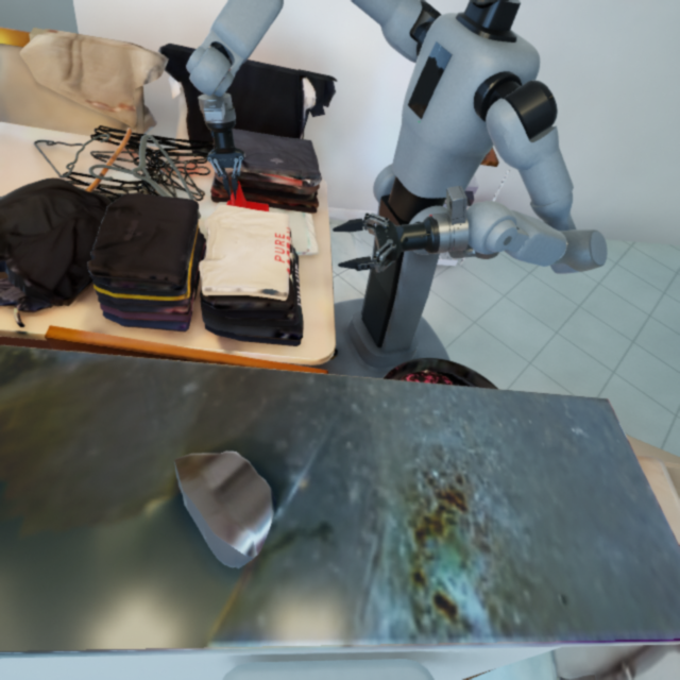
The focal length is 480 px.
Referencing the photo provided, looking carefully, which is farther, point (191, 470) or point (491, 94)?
point (491, 94)

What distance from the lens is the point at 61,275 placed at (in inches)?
40.73

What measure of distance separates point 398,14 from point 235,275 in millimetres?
755

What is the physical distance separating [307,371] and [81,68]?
1340 millimetres

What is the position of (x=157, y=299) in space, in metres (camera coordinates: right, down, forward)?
(-0.375, -0.084, 0.994)

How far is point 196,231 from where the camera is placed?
1110mm

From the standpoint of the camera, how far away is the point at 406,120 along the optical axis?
46.85 inches

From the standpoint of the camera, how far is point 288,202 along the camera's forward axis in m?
1.427

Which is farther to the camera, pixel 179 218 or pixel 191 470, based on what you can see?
pixel 179 218

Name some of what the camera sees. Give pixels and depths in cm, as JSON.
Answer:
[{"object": "beige cloth", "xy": [69, 65], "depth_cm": 145.6}]

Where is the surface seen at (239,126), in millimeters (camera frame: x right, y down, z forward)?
(-355, -752, 1708)

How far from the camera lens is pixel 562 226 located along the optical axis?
1105 mm

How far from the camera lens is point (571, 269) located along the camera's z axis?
3.699 feet

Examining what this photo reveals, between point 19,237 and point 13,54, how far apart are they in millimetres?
822

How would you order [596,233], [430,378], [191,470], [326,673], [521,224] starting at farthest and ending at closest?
[430,378], [596,233], [521,224], [326,673], [191,470]

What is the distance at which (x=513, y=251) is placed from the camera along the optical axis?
36.61 inches

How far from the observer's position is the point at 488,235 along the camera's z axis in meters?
0.875

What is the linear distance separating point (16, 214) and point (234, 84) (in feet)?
3.021
